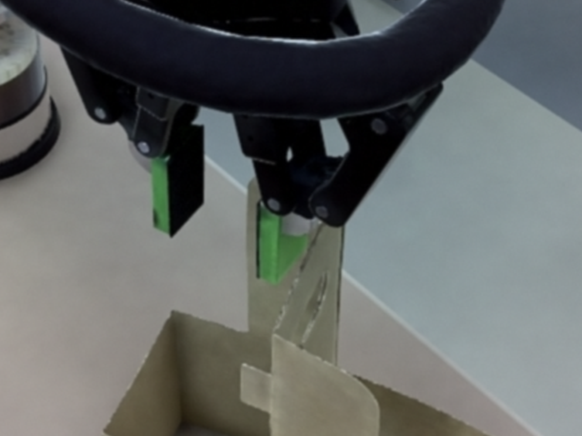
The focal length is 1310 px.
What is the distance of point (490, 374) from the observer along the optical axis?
187.1cm

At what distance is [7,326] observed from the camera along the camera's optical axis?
748 mm

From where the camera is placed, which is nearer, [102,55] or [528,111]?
[102,55]

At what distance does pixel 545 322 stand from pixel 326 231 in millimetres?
1479

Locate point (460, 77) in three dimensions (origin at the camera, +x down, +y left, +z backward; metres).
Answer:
(-0.248, -0.299, -2.321)

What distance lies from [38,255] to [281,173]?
0.40 metres

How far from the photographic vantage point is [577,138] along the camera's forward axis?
7.293ft

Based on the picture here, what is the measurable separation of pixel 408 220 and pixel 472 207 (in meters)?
0.11

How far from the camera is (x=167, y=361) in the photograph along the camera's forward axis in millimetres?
656

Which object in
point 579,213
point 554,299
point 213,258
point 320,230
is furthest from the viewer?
point 579,213

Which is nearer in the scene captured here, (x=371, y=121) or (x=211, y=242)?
(x=371, y=121)

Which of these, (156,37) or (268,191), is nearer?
(156,37)

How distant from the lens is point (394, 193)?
2114mm

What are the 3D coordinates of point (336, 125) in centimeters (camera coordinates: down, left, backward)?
(-15.7, -7.7, -222.0)

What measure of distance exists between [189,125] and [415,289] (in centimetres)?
153.3

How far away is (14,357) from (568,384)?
1.27 meters

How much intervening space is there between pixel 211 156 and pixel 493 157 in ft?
1.53

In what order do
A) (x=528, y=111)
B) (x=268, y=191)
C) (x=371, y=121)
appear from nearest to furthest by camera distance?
(x=371, y=121)
(x=268, y=191)
(x=528, y=111)

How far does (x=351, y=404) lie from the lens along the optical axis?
1.572 feet

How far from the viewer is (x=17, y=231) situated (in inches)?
31.48

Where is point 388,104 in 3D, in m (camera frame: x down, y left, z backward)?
(-0.026, -0.022, -0.295)

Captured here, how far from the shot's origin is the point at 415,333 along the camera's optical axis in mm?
759

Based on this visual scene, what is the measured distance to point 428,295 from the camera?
1.97 metres
